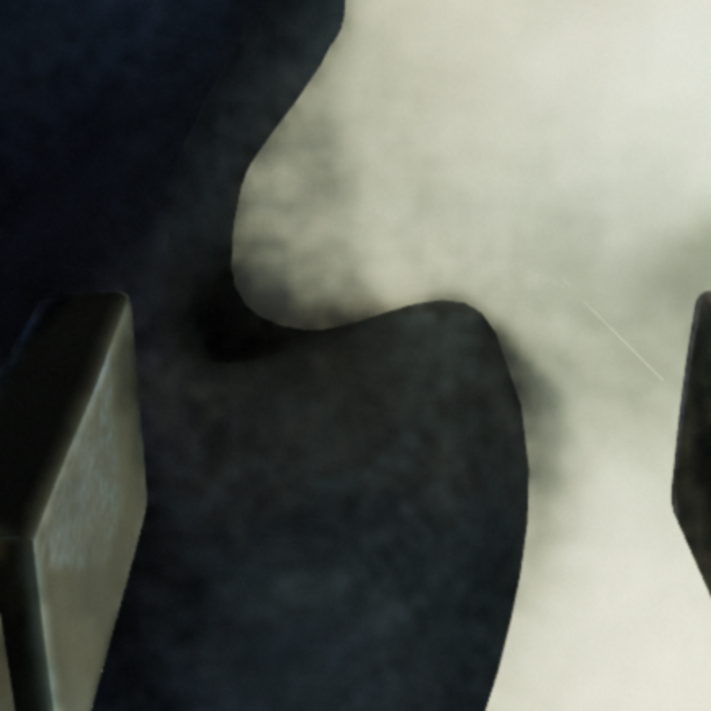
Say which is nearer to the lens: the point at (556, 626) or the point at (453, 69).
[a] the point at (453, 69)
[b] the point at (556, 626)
a

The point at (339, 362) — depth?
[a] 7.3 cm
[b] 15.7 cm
b

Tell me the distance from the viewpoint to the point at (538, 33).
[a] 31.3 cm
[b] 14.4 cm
b

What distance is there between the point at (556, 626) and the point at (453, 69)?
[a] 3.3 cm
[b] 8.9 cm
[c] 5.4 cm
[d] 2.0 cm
b

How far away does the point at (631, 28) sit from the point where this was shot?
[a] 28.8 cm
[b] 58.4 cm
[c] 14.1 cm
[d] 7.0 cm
c

